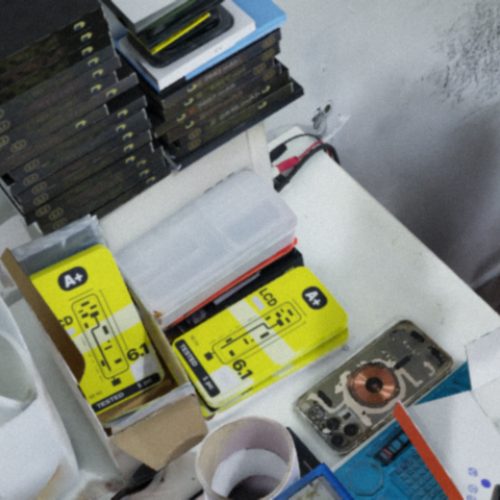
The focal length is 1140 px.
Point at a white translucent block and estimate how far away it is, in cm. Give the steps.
Position in the image: (209, 225)
Edge pixels: (135, 295), (282, 198)
Size in pixels = √((282 - 135)² + (295 - 198)²) = 176 px
Physical size ≈ 19.1 cm
Depth = focal length × physical size / size in pixels = 1140 × 19.1 / 176 = 123.7 cm
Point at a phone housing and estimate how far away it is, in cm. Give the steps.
Position in the image: (382, 367)
Edge pixels: (315, 431), (431, 339)
Size in pixels = √((431 - 315)² + (431 - 339)²) = 148 px
Physical size ≈ 16.1 cm
Depth = focal length × physical size / size in pixels = 1140 × 16.1 / 148 = 124.0 cm
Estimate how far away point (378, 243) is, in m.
1.290
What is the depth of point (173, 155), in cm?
116.9
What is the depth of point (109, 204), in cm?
114.0
